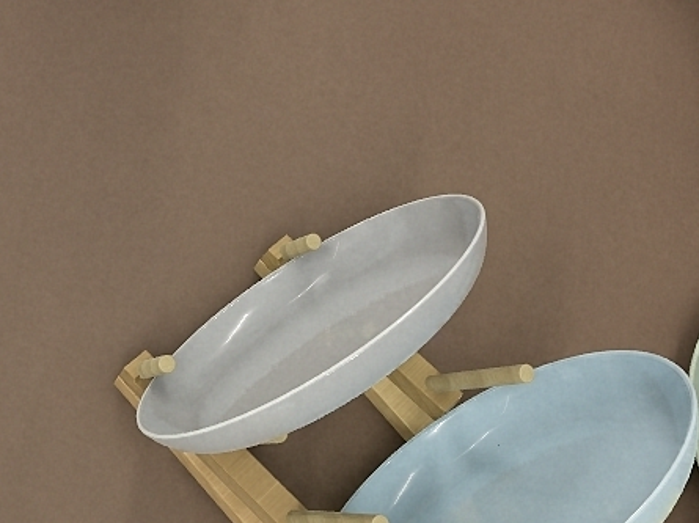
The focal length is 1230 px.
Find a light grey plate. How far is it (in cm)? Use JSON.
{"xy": [418, 252], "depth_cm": 60.1}
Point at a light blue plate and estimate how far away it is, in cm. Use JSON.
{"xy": [476, 515], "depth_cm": 55.1}
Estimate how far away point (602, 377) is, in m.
0.572
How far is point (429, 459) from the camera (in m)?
0.606
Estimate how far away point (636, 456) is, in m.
0.517
